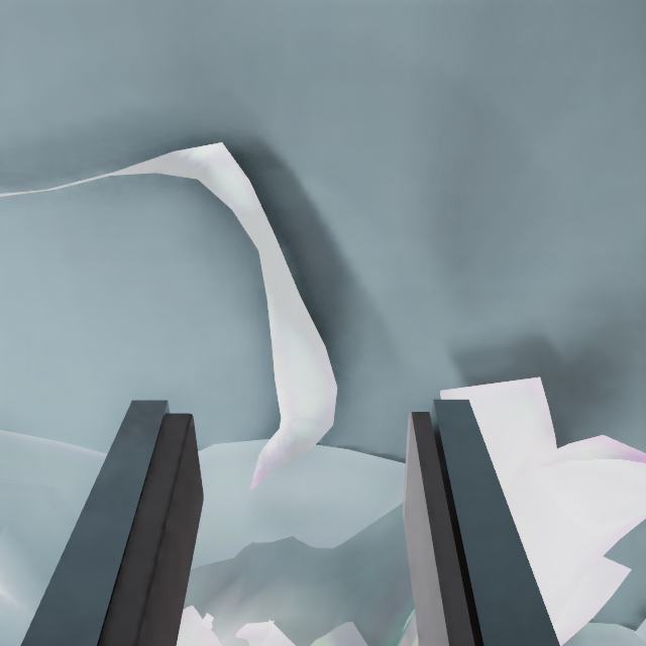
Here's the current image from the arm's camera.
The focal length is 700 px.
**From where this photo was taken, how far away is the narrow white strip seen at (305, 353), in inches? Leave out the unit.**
3.8

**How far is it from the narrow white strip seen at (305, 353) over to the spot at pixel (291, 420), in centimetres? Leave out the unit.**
1.6

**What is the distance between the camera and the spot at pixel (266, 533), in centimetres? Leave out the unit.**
12.4

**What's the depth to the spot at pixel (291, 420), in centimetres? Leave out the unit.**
10.8

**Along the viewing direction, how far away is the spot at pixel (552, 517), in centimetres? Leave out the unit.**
10.4

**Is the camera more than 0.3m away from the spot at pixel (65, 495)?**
nope

